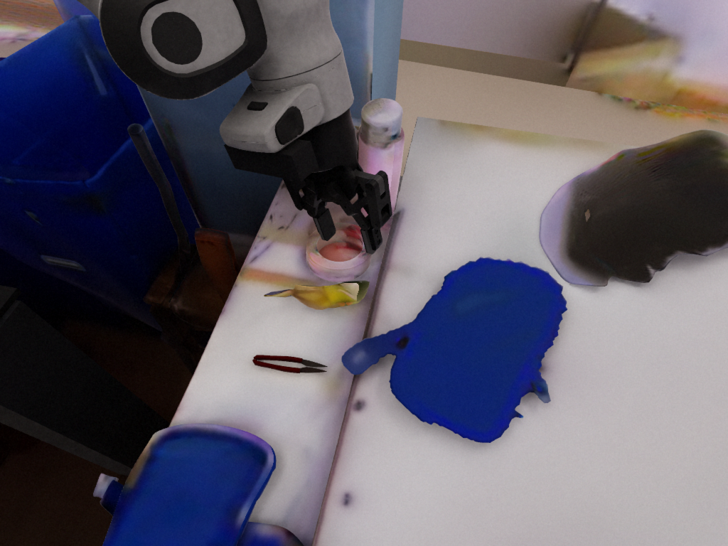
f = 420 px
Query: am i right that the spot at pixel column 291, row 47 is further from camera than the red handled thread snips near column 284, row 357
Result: no
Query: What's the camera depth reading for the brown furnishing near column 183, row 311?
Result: 103.4 centimeters
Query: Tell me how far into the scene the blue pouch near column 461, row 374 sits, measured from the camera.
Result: 55.3 centimeters
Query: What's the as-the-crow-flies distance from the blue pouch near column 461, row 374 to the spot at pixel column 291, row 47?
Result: 42.4 centimeters
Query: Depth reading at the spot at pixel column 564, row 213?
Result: 75.5 centimeters
